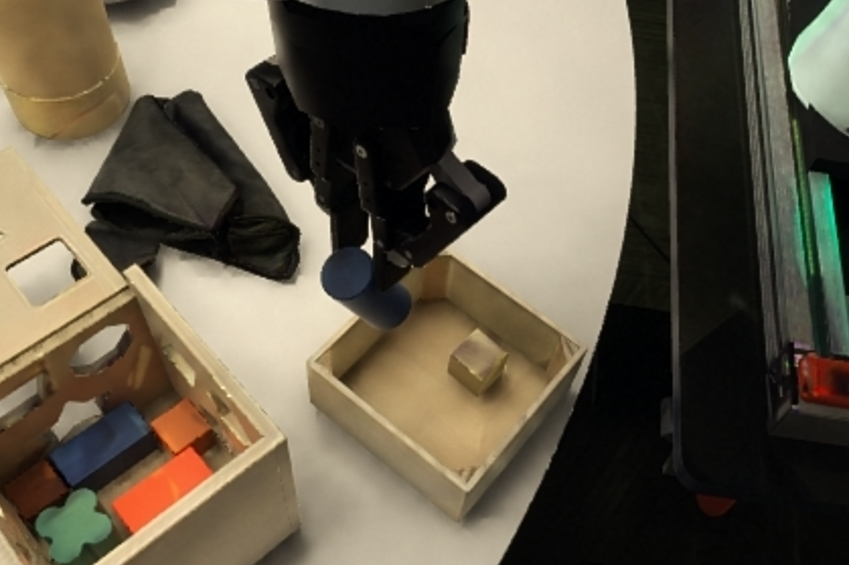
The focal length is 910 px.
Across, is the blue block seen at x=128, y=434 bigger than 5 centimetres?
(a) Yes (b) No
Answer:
(b) No
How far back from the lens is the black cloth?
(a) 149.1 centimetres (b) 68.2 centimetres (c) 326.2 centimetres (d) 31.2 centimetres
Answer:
(b) 68.2 centimetres
